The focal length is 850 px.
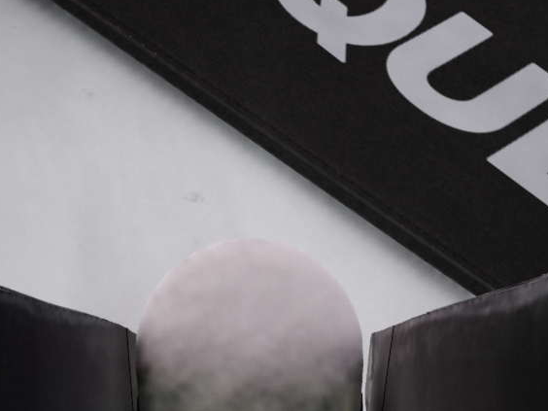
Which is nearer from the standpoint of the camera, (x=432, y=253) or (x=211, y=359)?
(x=211, y=359)

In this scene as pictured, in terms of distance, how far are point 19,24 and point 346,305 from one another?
0.201 m

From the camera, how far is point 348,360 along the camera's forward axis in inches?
3.52

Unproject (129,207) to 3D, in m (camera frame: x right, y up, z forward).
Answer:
(-0.041, -0.001, 0.236)

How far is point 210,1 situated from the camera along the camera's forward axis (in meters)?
0.268

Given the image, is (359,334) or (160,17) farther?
(160,17)

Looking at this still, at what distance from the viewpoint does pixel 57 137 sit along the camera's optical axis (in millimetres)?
243

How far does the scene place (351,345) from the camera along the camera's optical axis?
0.090m

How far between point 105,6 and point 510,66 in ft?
0.434

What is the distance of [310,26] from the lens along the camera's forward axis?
272mm

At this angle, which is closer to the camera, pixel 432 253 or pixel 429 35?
pixel 432 253

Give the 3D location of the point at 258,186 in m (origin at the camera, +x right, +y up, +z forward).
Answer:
(-0.004, 0.006, 0.247)

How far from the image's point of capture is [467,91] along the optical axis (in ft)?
0.894

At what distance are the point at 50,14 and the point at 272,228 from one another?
100 mm

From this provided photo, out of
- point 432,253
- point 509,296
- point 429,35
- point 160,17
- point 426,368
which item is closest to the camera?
point 509,296

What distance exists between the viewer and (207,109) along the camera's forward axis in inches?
9.87

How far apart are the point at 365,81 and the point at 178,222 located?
76 millimetres

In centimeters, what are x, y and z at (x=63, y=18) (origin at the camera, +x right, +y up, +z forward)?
(-6.6, 5.9, 26.5)

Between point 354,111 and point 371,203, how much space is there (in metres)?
0.034

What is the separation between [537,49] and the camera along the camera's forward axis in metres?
0.287

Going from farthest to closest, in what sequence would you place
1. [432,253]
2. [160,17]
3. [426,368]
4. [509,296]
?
[160,17] > [432,253] > [426,368] > [509,296]

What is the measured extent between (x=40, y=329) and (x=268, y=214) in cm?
18.4

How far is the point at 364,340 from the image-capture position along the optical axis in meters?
0.230
